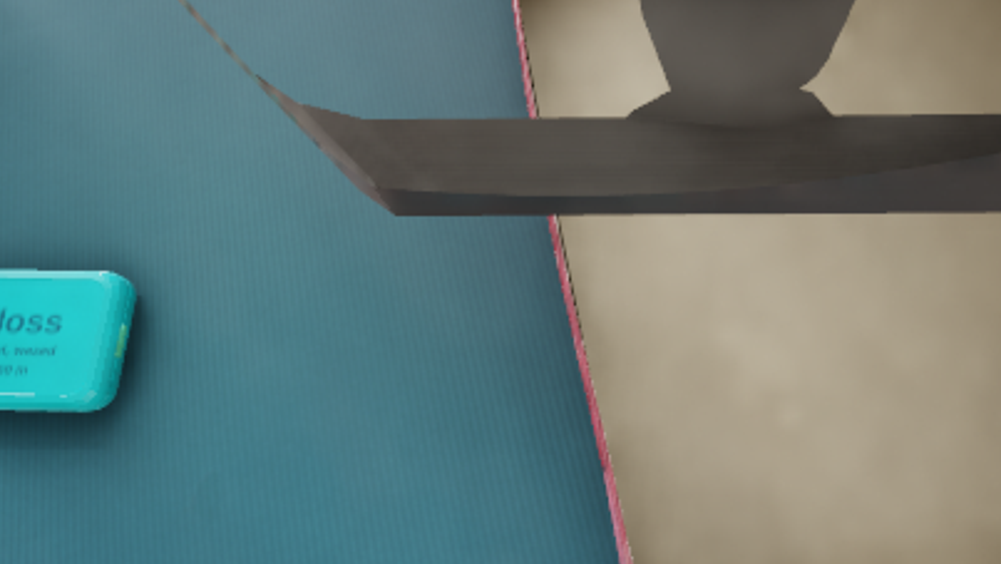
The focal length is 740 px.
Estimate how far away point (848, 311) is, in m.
0.219
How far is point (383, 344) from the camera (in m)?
0.223
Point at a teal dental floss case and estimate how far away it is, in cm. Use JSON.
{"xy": [28, 324], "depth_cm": 21.6}
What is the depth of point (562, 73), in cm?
24.6
